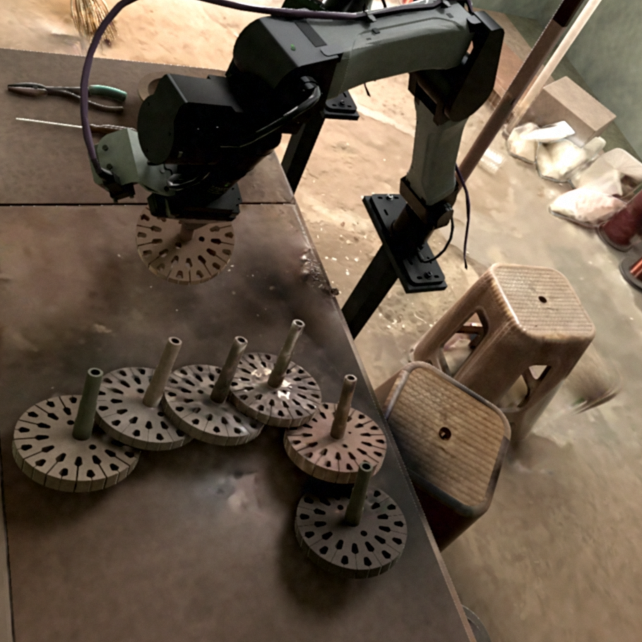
The z-distance from the camera to the dark slotted disc at (360, 519) is 66.4 cm.
The z-distance from the camera to the pliers at (44, 91) is 93.2 cm.
The z-distance from the camera to the brown stool at (516, 337) is 151.0 cm.
The z-distance from the camera to pixel (524, 438) is 185.8 cm.
The z-distance from the camera to pixel (350, 33) is 52.7 cm.
The z-distance from the camera to pixel (188, 343) is 77.7 cm.
